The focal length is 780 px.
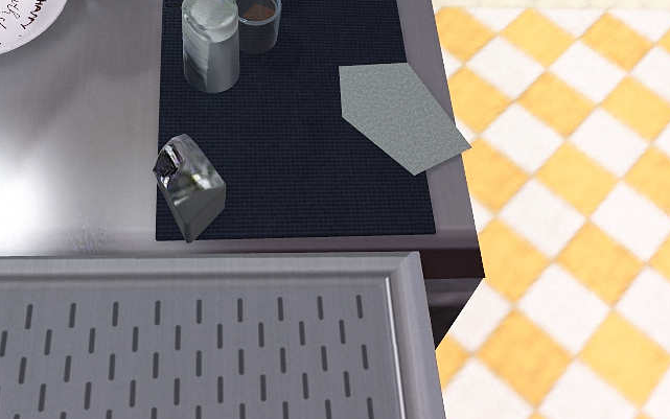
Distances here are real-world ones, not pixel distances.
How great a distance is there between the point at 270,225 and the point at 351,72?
32.7 cm

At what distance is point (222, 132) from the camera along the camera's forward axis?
1235mm

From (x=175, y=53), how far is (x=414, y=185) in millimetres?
458

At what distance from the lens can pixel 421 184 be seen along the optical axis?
123.0cm

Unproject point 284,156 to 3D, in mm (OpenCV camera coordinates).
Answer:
(-79, -84, 1226)

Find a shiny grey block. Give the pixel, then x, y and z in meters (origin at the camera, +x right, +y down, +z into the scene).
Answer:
[181, 178], at (-0.221, -0.045, 1.123)

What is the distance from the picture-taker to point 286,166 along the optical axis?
1.217 metres

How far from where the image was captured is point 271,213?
3.847 feet

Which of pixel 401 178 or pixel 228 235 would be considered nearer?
pixel 228 235

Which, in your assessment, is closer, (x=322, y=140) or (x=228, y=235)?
(x=228, y=235)

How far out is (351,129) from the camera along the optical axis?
4.158 ft

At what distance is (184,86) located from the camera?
4.169ft

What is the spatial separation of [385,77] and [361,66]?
46 mm

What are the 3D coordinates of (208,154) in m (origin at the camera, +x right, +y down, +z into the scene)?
(-0.197, -0.086, 1.212)

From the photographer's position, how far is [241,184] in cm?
119.2

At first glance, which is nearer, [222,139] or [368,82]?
[222,139]

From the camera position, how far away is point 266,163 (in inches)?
47.86

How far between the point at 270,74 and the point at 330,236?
0.315m
